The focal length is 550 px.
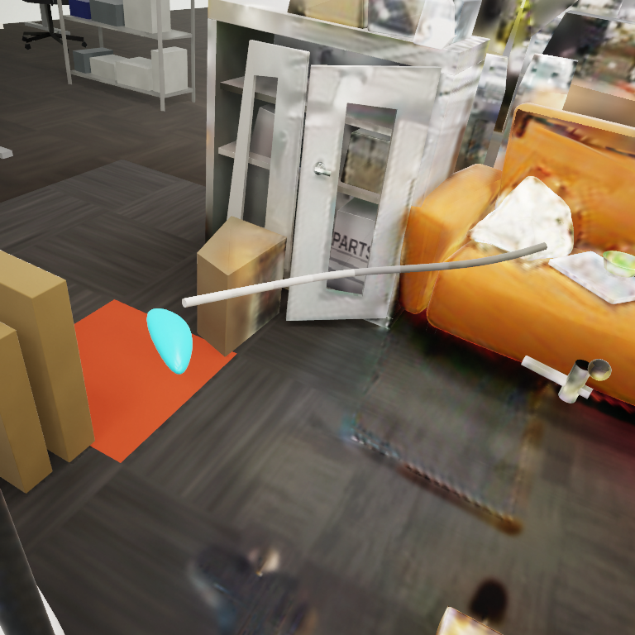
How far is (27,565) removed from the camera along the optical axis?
35.8 centimetres

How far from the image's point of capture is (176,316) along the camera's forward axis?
1334mm

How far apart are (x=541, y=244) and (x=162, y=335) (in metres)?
1.002

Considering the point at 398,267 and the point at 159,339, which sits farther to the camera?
the point at 159,339

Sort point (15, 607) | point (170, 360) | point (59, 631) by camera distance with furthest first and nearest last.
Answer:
1. point (170, 360)
2. point (59, 631)
3. point (15, 607)

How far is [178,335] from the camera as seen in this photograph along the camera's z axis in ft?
4.148

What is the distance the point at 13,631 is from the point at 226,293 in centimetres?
27.0

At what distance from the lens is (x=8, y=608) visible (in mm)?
355

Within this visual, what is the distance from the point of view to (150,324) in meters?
1.286

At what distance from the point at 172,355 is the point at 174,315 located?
158mm

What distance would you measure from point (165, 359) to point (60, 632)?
29.23 inches

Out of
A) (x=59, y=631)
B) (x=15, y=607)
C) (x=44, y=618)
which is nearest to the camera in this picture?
(x=15, y=607)

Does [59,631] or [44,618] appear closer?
[44,618]

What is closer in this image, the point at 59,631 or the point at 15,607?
the point at 15,607

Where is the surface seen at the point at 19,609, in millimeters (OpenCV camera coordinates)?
(-195, 192, 360)

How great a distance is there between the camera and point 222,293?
360 mm

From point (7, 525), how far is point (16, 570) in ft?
0.126

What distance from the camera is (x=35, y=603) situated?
372mm

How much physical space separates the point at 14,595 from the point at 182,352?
0.883m

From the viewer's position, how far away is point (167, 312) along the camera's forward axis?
1.339m

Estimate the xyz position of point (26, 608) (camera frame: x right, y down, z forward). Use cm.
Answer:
(-19.3, 19.3, 36.5)

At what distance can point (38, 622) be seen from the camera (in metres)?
0.381

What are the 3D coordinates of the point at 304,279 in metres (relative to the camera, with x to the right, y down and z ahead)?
(-0.009, -0.028, 0.407)
